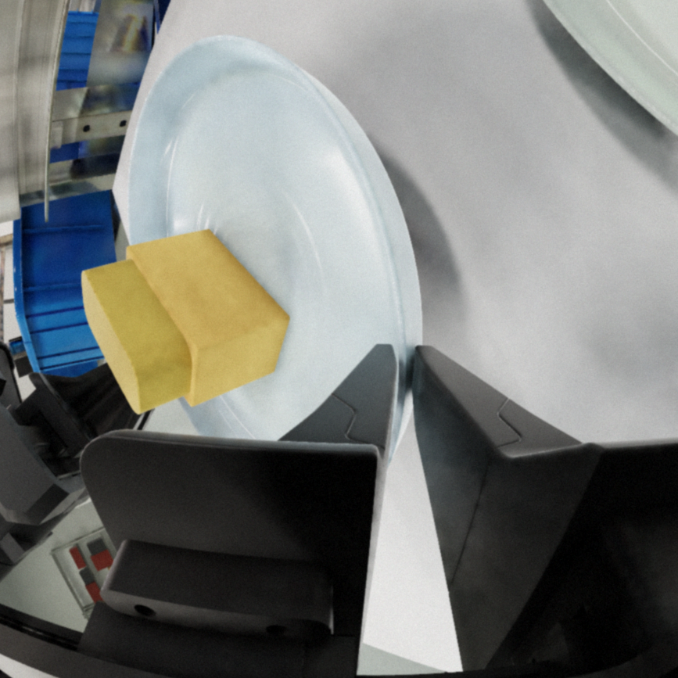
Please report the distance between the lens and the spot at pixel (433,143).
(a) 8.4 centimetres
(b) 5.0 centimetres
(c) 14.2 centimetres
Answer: (c)
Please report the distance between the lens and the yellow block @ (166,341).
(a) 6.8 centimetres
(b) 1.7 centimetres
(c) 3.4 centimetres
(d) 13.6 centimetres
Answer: (d)
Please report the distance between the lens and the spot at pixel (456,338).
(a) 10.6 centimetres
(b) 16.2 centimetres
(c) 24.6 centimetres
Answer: (b)
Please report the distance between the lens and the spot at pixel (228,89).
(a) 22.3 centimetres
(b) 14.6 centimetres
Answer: (b)
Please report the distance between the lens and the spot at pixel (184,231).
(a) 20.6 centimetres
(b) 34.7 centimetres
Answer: (a)
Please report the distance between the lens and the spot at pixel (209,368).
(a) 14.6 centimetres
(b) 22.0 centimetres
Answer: (a)
